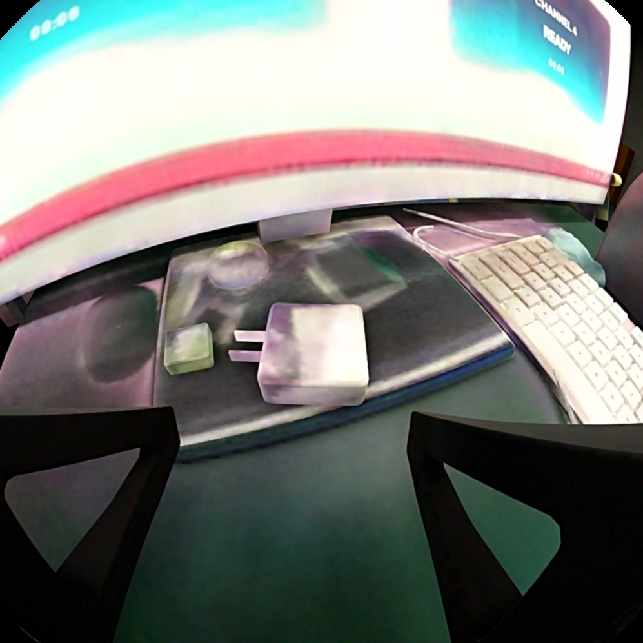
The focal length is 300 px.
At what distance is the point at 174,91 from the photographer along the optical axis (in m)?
0.06

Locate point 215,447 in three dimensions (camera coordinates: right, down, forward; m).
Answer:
(-0.045, 0.053, 0.113)

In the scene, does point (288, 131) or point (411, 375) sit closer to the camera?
point (288, 131)

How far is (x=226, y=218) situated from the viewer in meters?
0.10

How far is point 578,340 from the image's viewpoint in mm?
144

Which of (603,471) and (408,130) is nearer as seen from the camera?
(603,471)

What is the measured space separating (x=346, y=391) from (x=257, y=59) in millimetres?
124

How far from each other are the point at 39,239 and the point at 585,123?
30.1 cm

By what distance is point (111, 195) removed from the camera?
74 mm

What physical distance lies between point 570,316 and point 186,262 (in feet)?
0.93

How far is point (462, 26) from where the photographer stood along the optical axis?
0.07m

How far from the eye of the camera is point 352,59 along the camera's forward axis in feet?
0.23

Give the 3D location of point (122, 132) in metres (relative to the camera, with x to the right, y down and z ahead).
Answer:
(-0.061, -0.058, 0.064)

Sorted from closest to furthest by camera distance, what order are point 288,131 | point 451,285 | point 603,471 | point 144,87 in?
point 603,471, point 144,87, point 288,131, point 451,285

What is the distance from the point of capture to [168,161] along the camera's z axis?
76 millimetres

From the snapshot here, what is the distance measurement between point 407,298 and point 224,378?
0.377 ft

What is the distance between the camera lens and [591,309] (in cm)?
15.9
